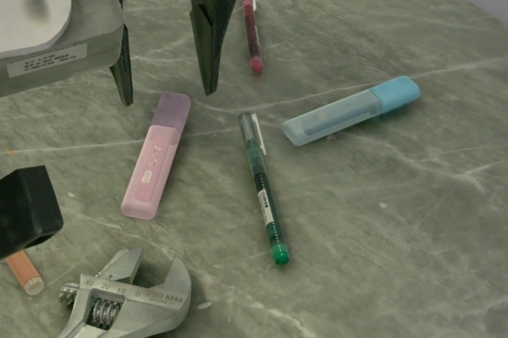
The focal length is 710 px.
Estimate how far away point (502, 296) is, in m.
0.451
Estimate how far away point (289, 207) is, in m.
0.498
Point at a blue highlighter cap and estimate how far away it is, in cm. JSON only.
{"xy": [400, 91], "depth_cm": 56.7}
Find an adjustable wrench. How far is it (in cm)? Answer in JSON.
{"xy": [144, 318], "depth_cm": 40.9}
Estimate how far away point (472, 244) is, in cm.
48.1
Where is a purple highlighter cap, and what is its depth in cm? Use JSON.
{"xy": [169, 105], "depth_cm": 54.2}
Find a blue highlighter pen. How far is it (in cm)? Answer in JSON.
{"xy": [338, 109], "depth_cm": 55.2}
